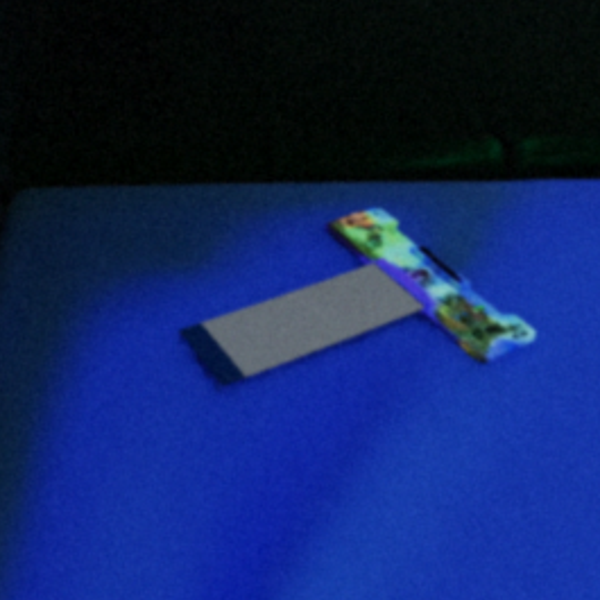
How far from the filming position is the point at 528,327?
0.409 metres

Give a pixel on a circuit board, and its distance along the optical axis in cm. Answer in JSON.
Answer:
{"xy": [293, 320], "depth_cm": 40.9}

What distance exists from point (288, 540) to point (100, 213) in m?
0.207

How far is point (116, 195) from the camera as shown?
485mm

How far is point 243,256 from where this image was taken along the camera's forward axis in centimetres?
44.9

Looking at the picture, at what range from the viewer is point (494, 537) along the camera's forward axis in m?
0.327

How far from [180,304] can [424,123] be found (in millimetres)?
251

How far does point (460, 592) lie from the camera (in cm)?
31.0

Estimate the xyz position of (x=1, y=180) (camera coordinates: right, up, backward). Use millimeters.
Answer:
(-153, 62, -538)

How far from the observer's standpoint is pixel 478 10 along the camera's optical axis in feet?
2.492

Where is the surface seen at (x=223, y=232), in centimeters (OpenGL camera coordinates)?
(-3.4, 3.1, -46.4)

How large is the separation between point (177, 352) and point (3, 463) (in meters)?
0.079

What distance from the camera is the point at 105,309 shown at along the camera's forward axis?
1.366ft

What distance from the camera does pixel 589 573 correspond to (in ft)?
1.028

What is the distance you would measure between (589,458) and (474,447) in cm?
4.3
